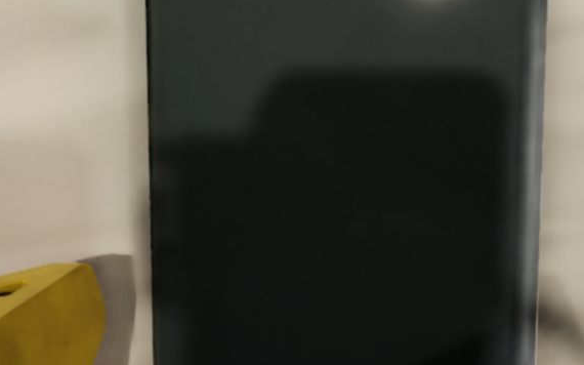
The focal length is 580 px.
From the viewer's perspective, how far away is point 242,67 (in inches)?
3.96

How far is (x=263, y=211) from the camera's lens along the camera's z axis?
0.104 m

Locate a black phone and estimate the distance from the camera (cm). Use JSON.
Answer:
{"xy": [326, 328], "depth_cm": 10.6}

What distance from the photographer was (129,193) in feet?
0.390

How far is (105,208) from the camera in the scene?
120 mm

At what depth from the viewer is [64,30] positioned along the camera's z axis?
115 mm

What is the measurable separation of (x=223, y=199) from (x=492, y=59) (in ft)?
0.173

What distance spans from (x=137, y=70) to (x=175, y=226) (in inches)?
1.24

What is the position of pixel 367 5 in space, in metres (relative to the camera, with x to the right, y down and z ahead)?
(0.013, -0.030, 0.095)

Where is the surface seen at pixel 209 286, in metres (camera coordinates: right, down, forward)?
(-0.014, 0.018, 0.108)

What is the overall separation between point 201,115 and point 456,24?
47mm

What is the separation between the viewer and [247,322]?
108 millimetres

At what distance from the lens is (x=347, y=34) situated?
0.317ft

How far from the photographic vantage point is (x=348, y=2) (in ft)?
0.314

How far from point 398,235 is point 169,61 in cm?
5.0
